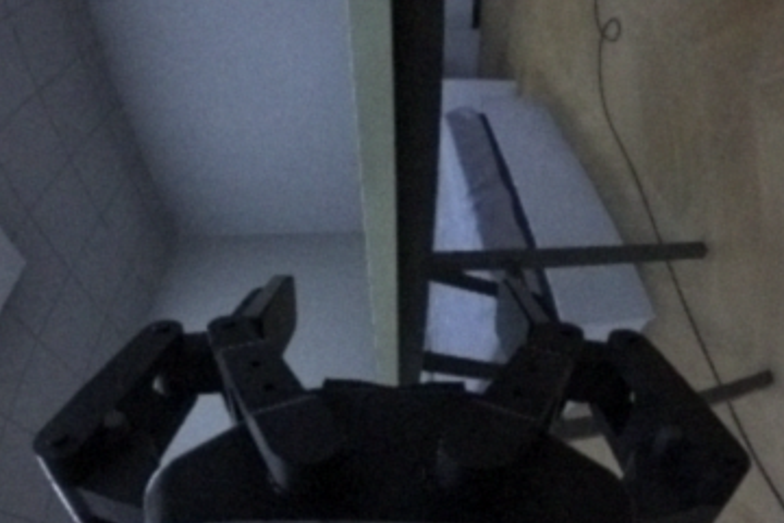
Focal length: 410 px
What's the image-vertical offset of the spot at <366, 118> from the gripper's line in the wrist camera?
(A) 6.5 cm up
(B) 6.5 cm down
(A)

In 3D, how far are the fingertips from the spot at <410, 271>?
(A) 8.3 cm
(B) 12.2 cm
(A)

From the tips of the fingers, how far forward along the approach axis is the spot at <366, 118>?
(A) 3.5 cm
(B) 15.8 cm
(C) 1.7 cm
(D) 7.5 cm
(C)

Is the gripper currently to the right of the spot at <366, 118>, so that it must move left?
(A) Yes
(B) No
(A)

